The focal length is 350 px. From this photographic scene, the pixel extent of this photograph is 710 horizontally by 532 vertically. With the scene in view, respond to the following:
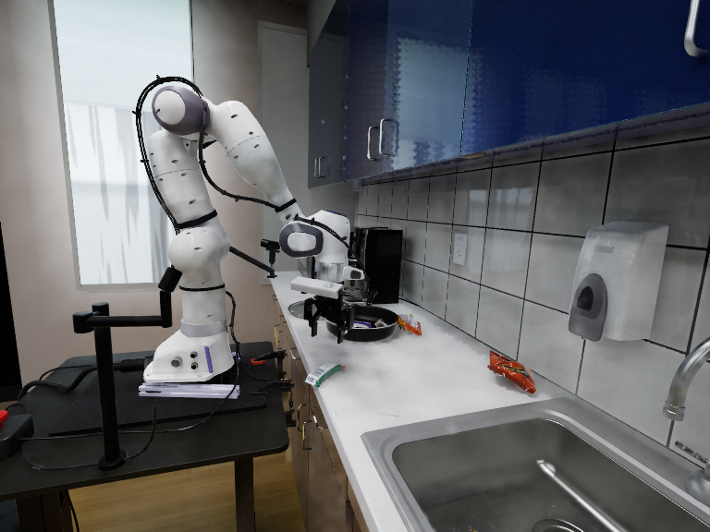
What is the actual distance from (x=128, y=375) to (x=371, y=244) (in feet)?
3.389

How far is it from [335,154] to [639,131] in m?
1.209

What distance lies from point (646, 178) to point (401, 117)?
59.1cm

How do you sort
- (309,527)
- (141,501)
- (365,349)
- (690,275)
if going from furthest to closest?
1. (141,501)
2. (309,527)
3. (365,349)
4. (690,275)

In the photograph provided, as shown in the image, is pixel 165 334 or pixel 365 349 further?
pixel 165 334

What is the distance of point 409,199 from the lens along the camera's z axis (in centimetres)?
173.9

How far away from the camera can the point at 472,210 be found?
4.152ft

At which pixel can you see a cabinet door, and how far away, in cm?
(320, 495), 104.5 cm

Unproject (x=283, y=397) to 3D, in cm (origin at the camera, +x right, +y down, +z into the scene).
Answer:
(-19.4, 35.6, 93.8)

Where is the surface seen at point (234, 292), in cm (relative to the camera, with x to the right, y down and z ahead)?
(-87.9, 19.2, 252.9)

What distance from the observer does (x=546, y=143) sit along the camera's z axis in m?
0.845

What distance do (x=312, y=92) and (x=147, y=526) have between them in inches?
92.36

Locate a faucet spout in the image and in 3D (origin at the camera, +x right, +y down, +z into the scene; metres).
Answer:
(681, 375), at (0.433, 0.145, 0.460)

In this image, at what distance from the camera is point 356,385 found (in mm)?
904

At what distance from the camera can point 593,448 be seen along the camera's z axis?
70.3 centimetres

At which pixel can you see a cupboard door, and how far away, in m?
(315,139), 2.083 m

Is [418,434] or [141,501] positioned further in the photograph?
[141,501]

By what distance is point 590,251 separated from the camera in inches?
29.61

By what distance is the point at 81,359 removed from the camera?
3.654 ft

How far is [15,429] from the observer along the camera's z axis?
0.701 metres

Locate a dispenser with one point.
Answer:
(595,307)
